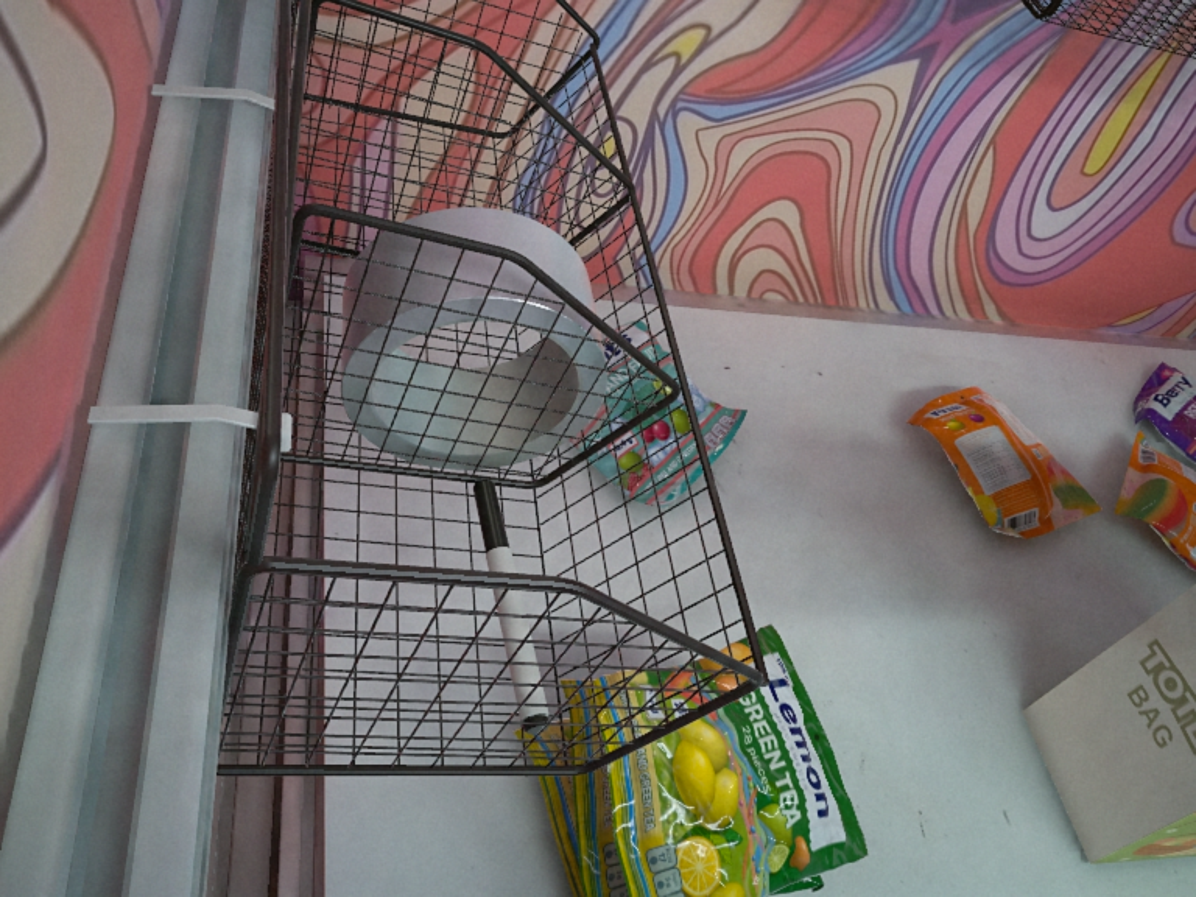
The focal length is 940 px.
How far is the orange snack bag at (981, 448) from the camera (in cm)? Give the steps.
Physical size ≈ 15.1 cm
Opposite edges: (934, 399), (1057, 528)
Apparent size = √((1057 − 934)² + (528 − 399)²) = 178 px
Distance from the camera = focal length × physical size / apparent size = 940 × 15.1 / 178 = 79.7 cm
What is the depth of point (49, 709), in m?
0.164
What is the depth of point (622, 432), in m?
0.358
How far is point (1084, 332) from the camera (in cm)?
107.1
